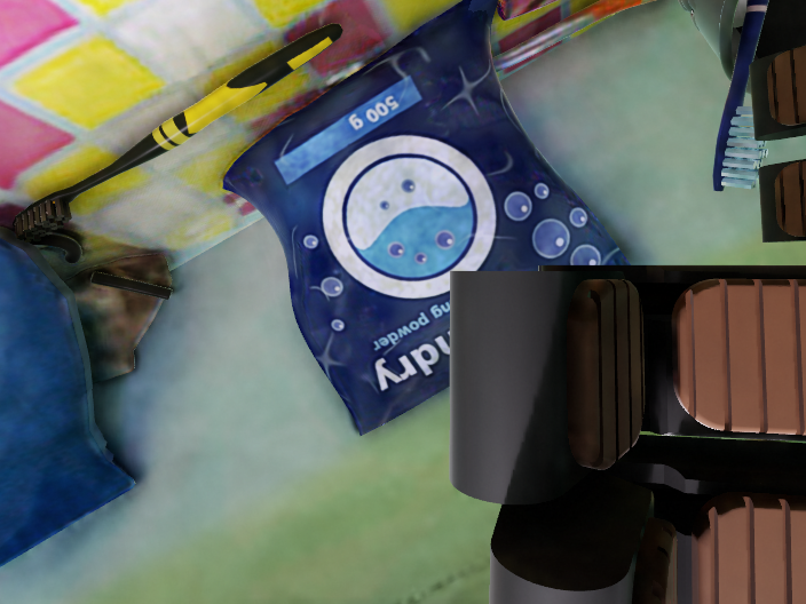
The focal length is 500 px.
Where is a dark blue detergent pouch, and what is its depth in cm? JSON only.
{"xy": [385, 239], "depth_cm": 25.2}
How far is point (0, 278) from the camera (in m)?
0.225
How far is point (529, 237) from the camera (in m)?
0.254
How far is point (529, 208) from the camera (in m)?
0.252
